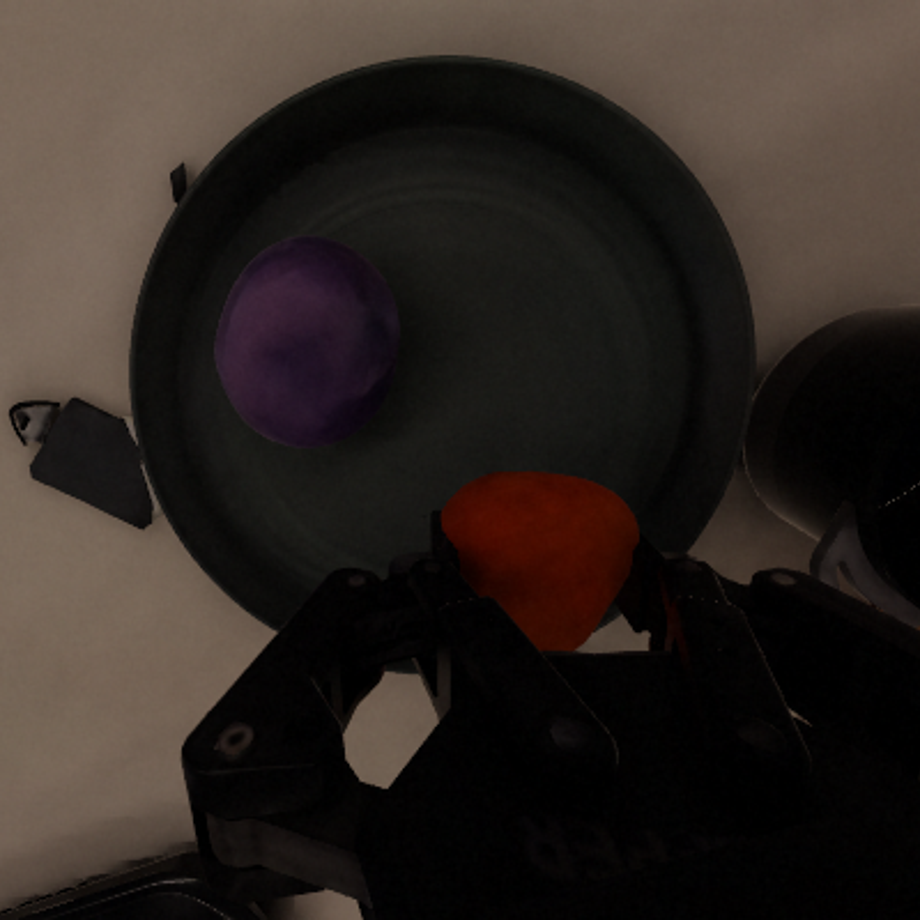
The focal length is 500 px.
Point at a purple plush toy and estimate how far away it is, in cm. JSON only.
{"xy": [277, 330], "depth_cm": 15.3}
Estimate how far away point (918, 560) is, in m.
0.21
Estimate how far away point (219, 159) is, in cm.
17.5
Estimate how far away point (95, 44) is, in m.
0.20
